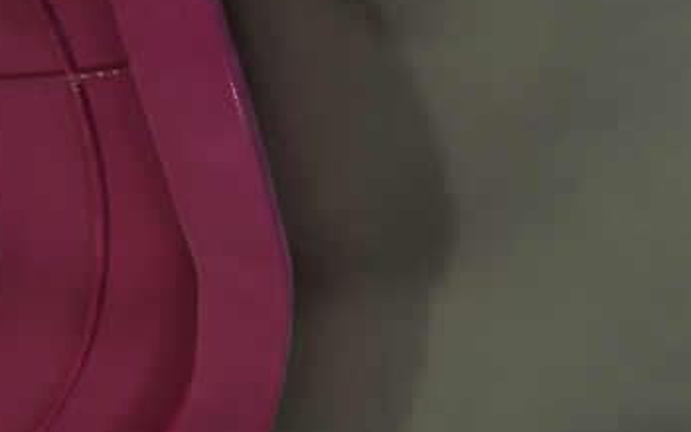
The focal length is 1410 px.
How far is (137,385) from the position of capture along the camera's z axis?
170 mm

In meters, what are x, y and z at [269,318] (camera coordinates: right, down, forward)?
(-0.008, 0.010, 0.144)

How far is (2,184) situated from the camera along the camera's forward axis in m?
0.16

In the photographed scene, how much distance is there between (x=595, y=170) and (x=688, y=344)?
2.6 cm

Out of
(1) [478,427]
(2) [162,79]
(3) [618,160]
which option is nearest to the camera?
(2) [162,79]

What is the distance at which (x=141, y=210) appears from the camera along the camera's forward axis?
0.16 meters

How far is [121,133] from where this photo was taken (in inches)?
5.94

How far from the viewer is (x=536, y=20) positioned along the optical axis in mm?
142

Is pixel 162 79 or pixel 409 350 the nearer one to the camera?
pixel 162 79

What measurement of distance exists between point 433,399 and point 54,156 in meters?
0.05

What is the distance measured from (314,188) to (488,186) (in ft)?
0.06

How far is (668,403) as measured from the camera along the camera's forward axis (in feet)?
0.55

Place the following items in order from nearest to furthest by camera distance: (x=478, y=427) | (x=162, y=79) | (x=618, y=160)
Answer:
1. (x=162, y=79)
2. (x=618, y=160)
3. (x=478, y=427)

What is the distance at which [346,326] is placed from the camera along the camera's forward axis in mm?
166

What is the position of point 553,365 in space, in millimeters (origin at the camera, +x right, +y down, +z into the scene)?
(25, 18, 166)

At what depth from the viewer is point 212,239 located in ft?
0.45

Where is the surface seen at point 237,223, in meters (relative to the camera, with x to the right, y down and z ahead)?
(-0.010, 0.001, 0.134)

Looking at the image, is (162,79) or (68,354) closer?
(162,79)

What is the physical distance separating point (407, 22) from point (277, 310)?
0.105ft

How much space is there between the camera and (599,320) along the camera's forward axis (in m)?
0.16

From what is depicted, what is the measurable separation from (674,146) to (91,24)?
0.06m

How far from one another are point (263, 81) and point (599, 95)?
0.115 ft
